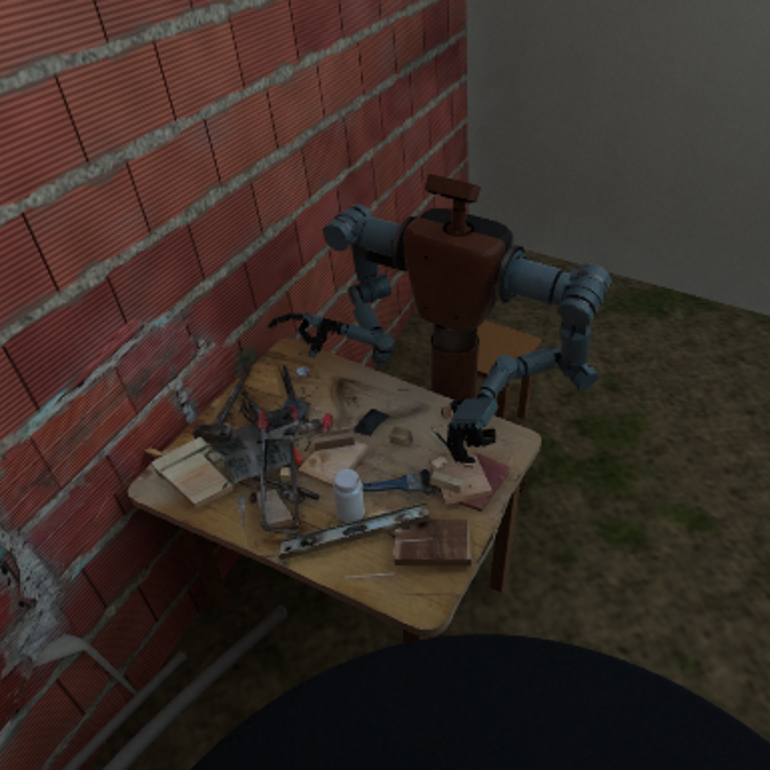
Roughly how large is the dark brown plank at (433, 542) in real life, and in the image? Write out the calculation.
Real size ≈ 18.4 cm
Edges: (395, 542), (468, 542)
Size in pixels = 468 − 395 = 73 px
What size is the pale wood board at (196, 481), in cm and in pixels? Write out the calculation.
Real size ≈ 11.0 cm
Edges: (182, 495), (212, 467)
Size in pixels = √((212 − 182)² + (495 − 467)²) = 41 px
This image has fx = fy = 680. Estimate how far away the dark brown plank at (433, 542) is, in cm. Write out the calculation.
Distance = focal length × real size / size in pixels = 680 × 18.4 / 73 = 171.4 cm
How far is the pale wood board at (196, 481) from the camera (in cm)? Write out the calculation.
Distance = focal length × real size / size in pixels = 680 × 11.0 / 41 = 182.4 cm
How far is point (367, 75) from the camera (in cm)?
278.5
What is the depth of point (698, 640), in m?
2.337
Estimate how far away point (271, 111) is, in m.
2.243
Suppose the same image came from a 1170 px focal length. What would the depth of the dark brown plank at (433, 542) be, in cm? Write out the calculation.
Distance = focal length × real size / size in pixels = 1170 × 18.4 / 73 = 294.9 cm
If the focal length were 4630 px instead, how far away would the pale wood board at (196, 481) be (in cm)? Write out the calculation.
Distance = focal length × real size / size in pixels = 4630 × 11.0 / 41 = 1242.2 cm
